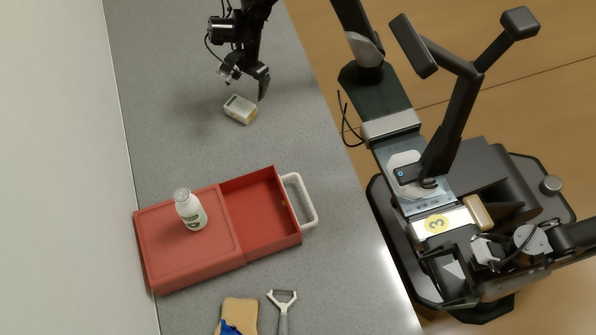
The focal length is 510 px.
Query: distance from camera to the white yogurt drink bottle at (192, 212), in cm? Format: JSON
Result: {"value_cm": 108}
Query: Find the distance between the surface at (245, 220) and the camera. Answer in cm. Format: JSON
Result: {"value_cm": 125}
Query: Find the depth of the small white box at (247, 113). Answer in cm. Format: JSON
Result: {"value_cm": 137}
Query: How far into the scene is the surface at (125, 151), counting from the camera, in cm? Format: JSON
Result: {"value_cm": 135}
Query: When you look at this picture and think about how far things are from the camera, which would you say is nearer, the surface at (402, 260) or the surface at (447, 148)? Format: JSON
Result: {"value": "surface at (447, 148)"}
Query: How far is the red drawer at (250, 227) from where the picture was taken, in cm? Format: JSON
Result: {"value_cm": 124}
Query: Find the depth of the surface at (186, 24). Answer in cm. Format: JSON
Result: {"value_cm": 160}
